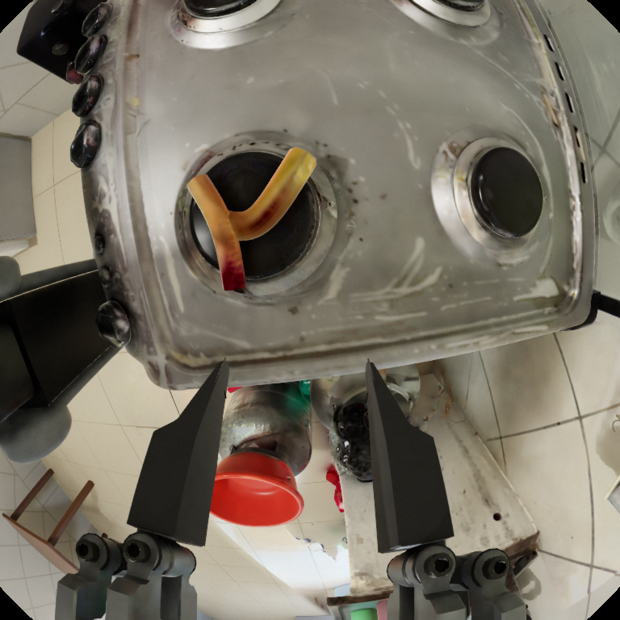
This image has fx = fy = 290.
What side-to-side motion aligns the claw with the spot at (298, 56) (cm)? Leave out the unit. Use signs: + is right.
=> -0.5
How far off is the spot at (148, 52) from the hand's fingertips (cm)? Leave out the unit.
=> 31.1
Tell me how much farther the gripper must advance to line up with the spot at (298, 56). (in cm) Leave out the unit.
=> 20.3
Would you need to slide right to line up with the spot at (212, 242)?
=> No
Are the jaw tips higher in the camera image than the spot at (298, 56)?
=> No
